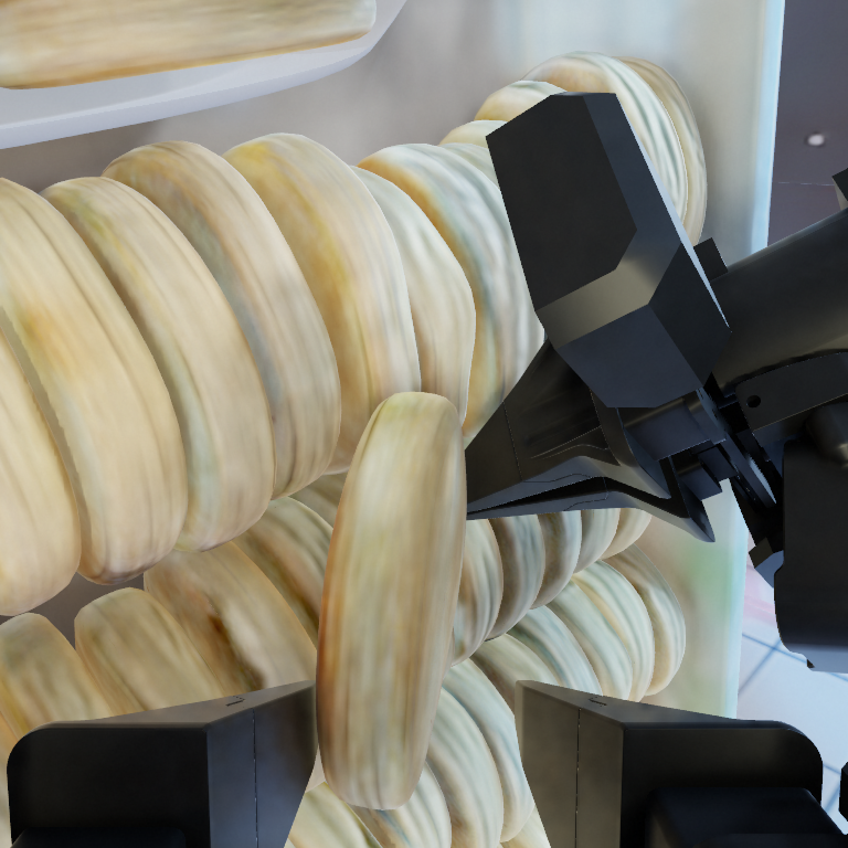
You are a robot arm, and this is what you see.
**Question:** gripper cam: up or down to line up with point column 526, row 426?
**Answer:** up

**Question:** Advance the TCP 6 inches along its approach direction: would it remain short of point column 701, row 555?
**Answer:** yes

**Question:** In this wrist-cam shot, is point column 617, row 624 right of the fingers?
**Answer:** yes

**Question:** What's the left-right separation from the fingertips to point column 701, row 555?
**Answer:** 5.6 inches to the right

**Question:** In this wrist-cam shot, is point column 526, row 426 on the left or the right side of the fingers?
**Answer:** right

